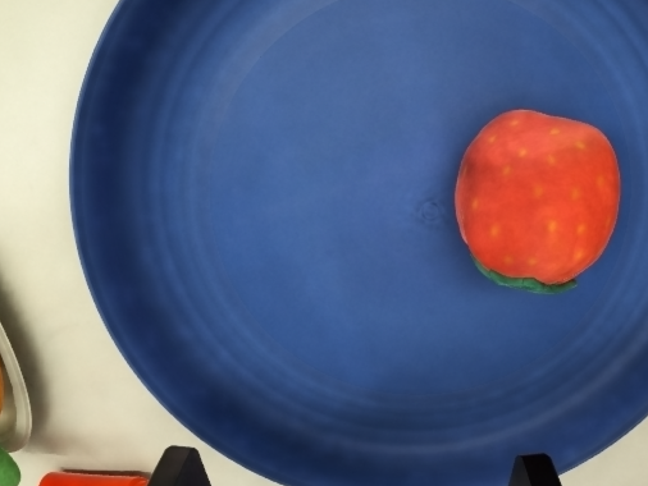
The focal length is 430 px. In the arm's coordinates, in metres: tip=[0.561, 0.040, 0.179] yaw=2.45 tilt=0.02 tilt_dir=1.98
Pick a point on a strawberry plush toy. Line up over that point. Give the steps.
Strawberry plush toy: at (544, 169)
Spot straight below the gripper: (366, 297)
Error right in the image: about 0.049 m
Error up in the image: about 0.057 m
Image right, in the arm's axes = (cos(yaw), sin(yaw)) = (cos(2.45), sin(2.45)) = (-0.770, 0.638)
Image up, in the arm's axes = (-sin(yaw), cos(yaw)) = (-0.638, -0.770)
Move = error right * image right + error up * image up = 0.049 * (-0.770, 0.638) + 0.057 * (-0.638, -0.770) = (-0.074, -0.013) m
Goal = tip + move = (0.561, 0.040) + (-0.074, -0.013) = (0.487, 0.027) m
Distance to move = sqrt((-0.074)^2 + (-0.013)^2) = 0.075 m
Lined up already (within 0.02 m)? 0.075 >= 0.02, so no
